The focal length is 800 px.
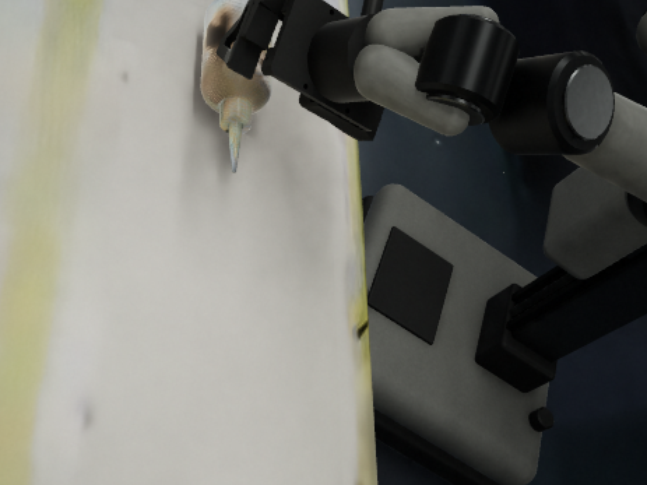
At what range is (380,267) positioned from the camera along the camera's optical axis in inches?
58.00

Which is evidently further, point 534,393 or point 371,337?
point 534,393

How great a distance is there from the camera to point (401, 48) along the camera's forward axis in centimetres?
50.8

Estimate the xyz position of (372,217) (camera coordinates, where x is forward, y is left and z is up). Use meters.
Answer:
(1.573, -0.097, 0.050)

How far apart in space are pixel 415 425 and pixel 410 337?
6.08 inches

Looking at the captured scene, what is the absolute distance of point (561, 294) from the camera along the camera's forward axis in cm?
134.0

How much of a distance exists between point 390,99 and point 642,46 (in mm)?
830

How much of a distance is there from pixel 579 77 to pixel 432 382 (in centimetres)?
99.6

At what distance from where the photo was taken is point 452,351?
4.825 feet

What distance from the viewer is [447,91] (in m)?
0.48

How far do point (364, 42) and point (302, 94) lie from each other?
76 mm

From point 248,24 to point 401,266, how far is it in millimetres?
995

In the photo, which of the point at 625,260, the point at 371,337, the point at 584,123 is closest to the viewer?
the point at 584,123

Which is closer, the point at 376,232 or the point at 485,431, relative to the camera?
the point at 485,431

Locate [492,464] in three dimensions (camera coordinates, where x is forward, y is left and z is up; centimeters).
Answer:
(142.3, -30.2, -39.7)

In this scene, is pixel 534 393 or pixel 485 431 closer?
pixel 485 431

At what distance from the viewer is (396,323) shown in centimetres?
143.6

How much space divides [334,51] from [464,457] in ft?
3.50

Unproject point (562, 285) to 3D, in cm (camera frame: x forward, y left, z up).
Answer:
(137.2, -41.3, -7.5)

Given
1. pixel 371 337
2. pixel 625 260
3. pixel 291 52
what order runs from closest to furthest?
pixel 291 52 → pixel 625 260 → pixel 371 337

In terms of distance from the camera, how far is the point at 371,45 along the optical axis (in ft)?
1.68

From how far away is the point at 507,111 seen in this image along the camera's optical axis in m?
0.50

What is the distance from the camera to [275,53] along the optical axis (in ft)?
1.75
